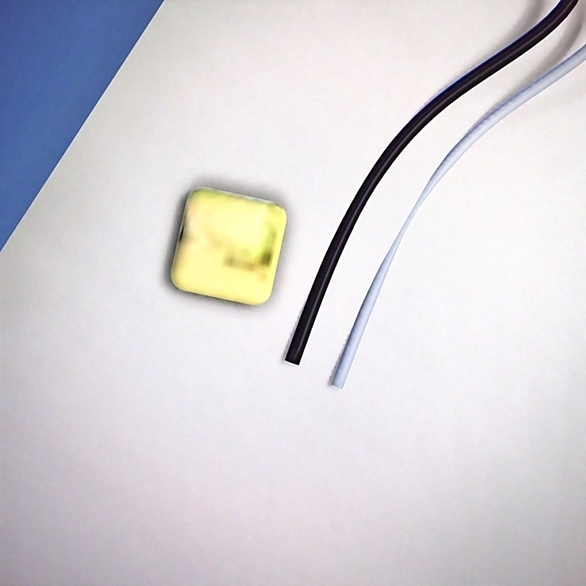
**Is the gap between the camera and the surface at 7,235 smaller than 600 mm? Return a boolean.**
True

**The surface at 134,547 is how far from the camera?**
Around 275 mm.

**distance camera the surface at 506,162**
Around 290 mm.

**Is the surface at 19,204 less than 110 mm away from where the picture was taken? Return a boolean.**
False

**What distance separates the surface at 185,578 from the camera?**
Around 275 mm.

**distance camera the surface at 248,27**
Around 288 mm.

